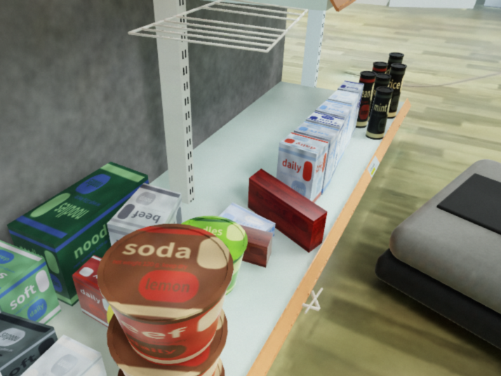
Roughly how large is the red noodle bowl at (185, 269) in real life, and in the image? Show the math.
Actual size ≈ 15.4 cm
Edge pixels: (139, 356), (180, 223)
Apparent size = √((180 - 139)² + (356 - 223)²) = 139 px
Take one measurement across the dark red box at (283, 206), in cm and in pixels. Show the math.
Actual size ≈ 21.1 cm
Edge pixels: (249, 180), (323, 236)
Apparent size = √((323 - 249)² + (236 - 180)²) = 93 px
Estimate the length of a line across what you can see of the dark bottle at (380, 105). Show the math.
Actual size ≈ 15.8 cm
Edge pixels: (373, 139), (385, 86)
Apparent size = √((385 - 373)² + (139 - 86)²) = 54 px
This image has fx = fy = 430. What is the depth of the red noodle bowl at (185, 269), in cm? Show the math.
Depth = focal length · actual size / apparent size = 430 · 15.4 / 139 = 47.6 cm
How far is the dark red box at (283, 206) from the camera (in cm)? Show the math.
Depth = focal length · actual size / apparent size = 430 · 21.1 / 93 = 97.6 cm
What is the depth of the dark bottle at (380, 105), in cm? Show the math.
Depth = focal length · actual size / apparent size = 430 · 15.8 / 54 = 125.8 cm
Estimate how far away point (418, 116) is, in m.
1.793
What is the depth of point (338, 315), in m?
0.963
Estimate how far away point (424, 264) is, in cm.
88.0
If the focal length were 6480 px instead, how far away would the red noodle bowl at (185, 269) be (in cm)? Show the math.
Depth = focal length · actual size / apparent size = 6480 · 15.4 / 139 = 717.9 cm
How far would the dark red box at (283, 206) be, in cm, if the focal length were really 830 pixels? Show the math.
Depth = focal length · actual size / apparent size = 830 · 21.1 / 93 = 188.3 cm
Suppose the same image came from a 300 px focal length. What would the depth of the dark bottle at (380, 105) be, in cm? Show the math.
Depth = focal length · actual size / apparent size = 300 · 15.8 / 54 = 87.8 cm
